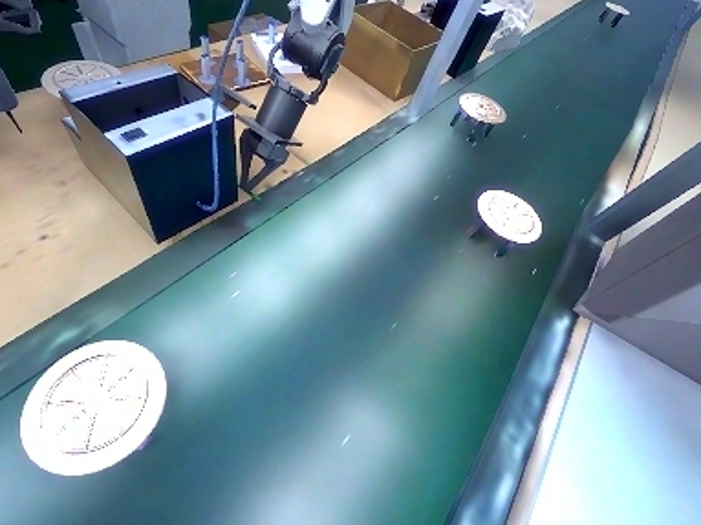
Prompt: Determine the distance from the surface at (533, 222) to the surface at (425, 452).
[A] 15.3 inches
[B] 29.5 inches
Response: A

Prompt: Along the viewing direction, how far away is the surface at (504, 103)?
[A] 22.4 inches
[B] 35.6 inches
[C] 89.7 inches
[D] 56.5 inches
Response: B

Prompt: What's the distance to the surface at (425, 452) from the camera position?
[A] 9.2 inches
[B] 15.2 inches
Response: B

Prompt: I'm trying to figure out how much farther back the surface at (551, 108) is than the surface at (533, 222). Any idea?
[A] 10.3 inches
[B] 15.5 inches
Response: B

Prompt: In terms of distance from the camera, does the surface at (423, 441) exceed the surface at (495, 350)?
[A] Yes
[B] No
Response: B

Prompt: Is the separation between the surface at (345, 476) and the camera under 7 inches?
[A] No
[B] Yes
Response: A

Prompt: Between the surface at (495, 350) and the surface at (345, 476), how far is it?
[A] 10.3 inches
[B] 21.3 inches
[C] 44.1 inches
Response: A

